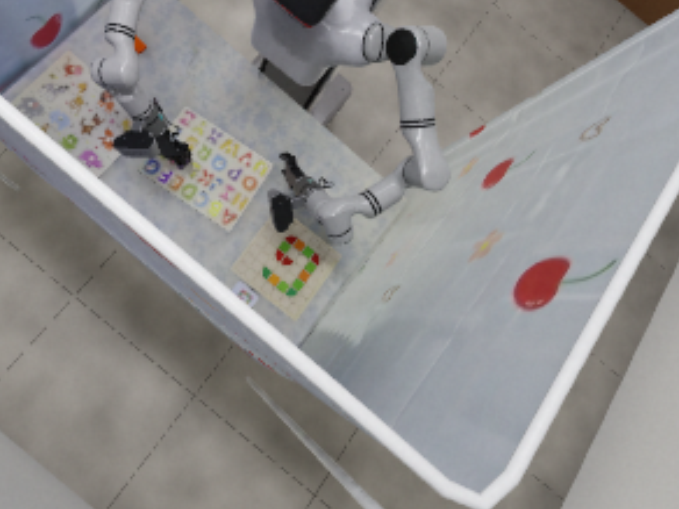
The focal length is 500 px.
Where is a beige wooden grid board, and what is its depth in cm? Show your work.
Pixel: (266, 249)
Opposite edges: (253, 237), (318, 287)
Apparent size = √((318 - 253)² + (287 - 237)²) = 82 px
True size ≈ 22.2 cm
Depth = focal length × true size / apparent size = 500 × 22.2 / 82 = 135.4 cm
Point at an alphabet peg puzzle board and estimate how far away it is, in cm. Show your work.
Pixel: (163, 173)
Opposite edges: (182, 202), (227, 134)
Apparent size = √((227 - 182)² + (202 - 134)²) = 82 px
True size ≈ 23.0 cm
Depth = focal length × true size / apparent size = 500 × 23.0 / 82 = 140.2 cm
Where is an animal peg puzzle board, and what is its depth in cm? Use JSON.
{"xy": [45, 128], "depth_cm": 131.0}
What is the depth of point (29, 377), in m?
1.83
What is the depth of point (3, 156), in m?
1.99
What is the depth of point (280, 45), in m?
1.17
